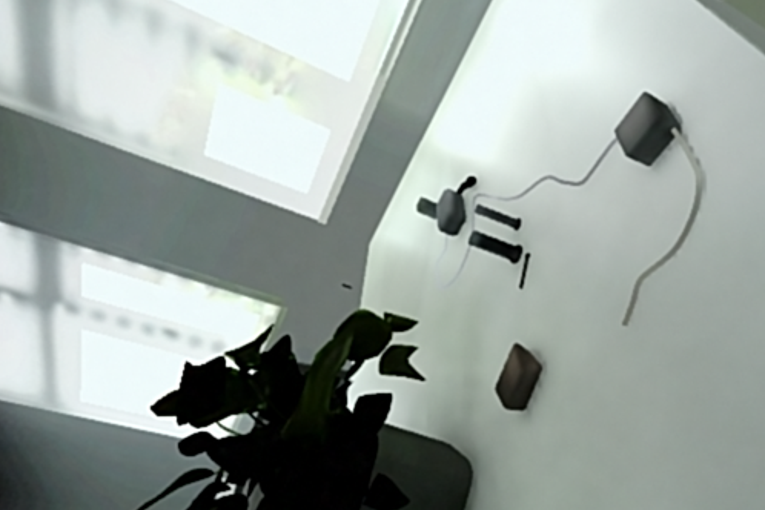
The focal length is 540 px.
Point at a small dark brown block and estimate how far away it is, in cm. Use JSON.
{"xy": [519, 387], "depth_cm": 57.1}
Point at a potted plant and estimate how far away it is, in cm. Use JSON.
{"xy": [380, 487], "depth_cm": 51.8}
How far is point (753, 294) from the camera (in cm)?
36.5
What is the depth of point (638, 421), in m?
0.425
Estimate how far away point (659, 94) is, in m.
0.547
